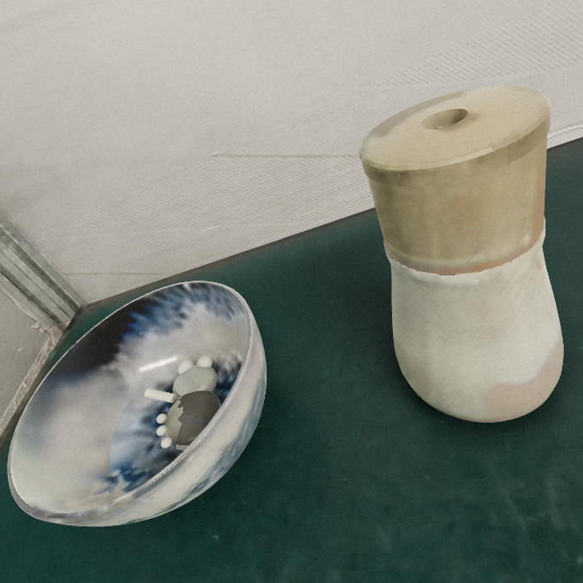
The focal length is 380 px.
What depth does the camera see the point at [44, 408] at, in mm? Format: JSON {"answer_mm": 180}
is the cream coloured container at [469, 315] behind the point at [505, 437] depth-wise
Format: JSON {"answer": false}
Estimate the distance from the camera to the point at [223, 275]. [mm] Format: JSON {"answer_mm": 316}
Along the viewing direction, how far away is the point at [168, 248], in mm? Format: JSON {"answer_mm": 363}
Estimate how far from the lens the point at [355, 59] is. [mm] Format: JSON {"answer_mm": 268}
